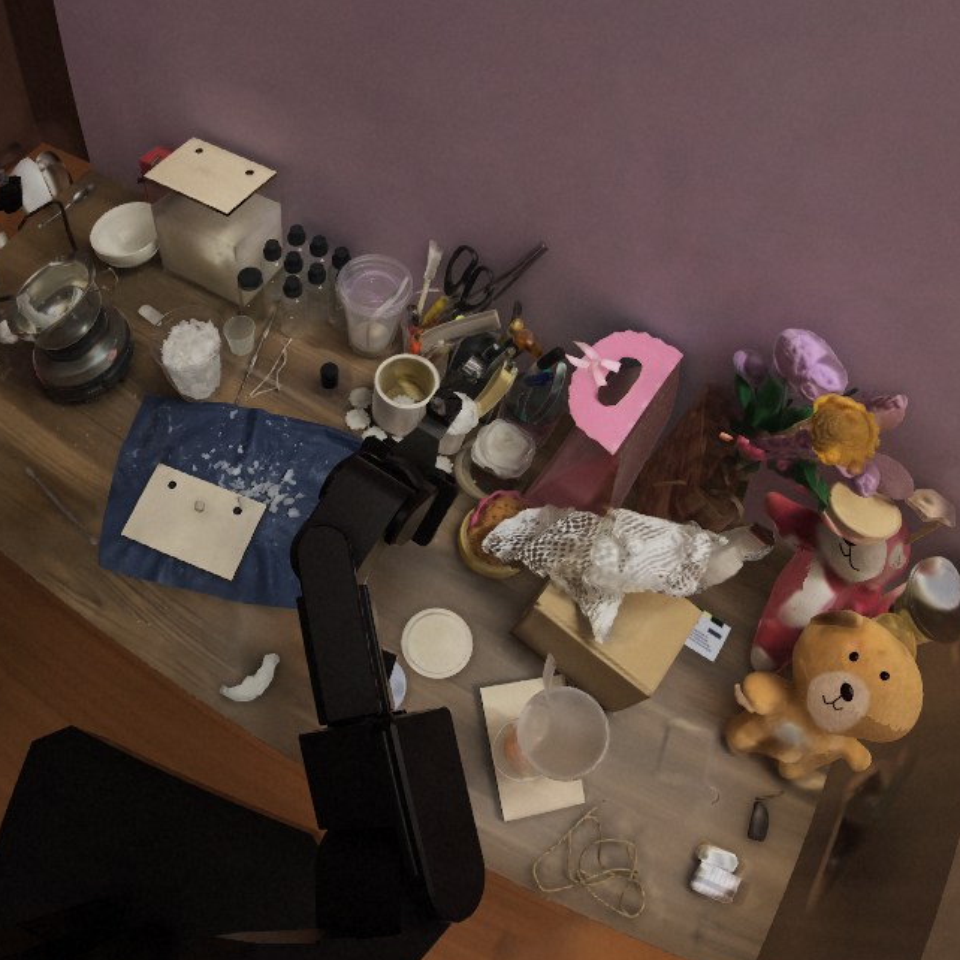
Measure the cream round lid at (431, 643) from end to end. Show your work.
True size ≈ 8.0 cm
Edge pixels: (401, 643), (472, 643)
Size in the image = 472 - 401 = 71 px
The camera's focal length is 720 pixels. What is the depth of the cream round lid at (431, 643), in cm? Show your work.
Depth = focal length · true size / size in the image = 720 · 8.0 / 71 = 81.1 cm
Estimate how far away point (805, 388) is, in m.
0.640
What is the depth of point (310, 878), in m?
1.098
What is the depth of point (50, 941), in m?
0.684
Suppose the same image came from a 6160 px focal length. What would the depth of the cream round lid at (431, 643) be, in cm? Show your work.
Depth = focal length · true size / size in the image = 6160 · 8.0 / 71 = 694.1 cm
